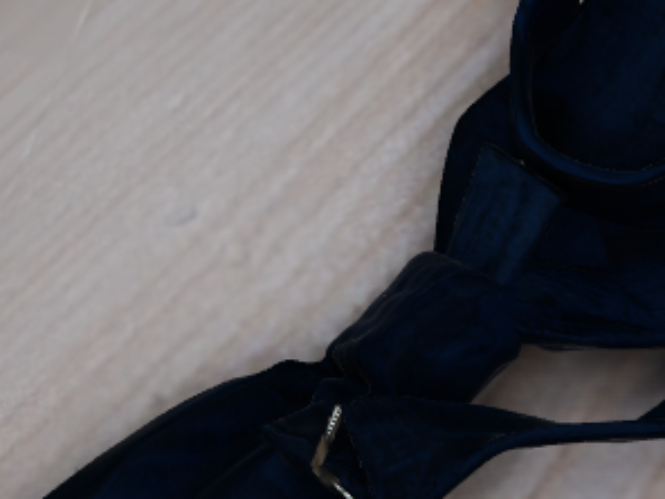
(1) Would you say pixel (544, 264) sits under 700 millimeters away from the camera? (Y/N)
Solution: Y.
(2) camera to pixel (607, 345) distance pls
Use millimetres.
Solution: 306 millimeters.
(3) How far are pixel (396, 394) and pixel (625, 345) from each other? Use millimetres.
Solution: 27 millimeters.
(4) How far would I have to move to get from pixel (661, 59) to pixel (90, 477) in a straight line? Use millimetres.
Solution: 79 millimeters.
(5) Does the gap between the lens and pixel (632, 255) exceed 200 millimeters? (Y/N)
Solution: Y.
(6) what is distance of pixel (396, 394) to the camera
Use millimetres.
Solution: 300 millimeters.
(7) What depth does the camera see pixel (661, 59) at? Use millimetres.
Solution: 313 millimeters.
